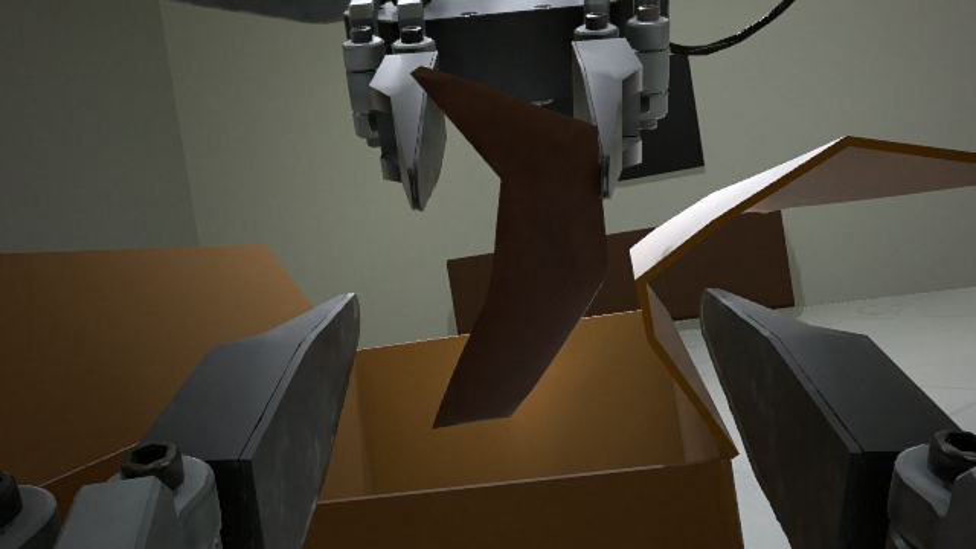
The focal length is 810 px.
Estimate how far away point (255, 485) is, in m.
0.079
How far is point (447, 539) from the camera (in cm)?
36.2
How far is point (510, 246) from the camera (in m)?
0.136
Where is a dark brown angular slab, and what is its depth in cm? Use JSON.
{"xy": [519, 144], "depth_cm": 13.0}
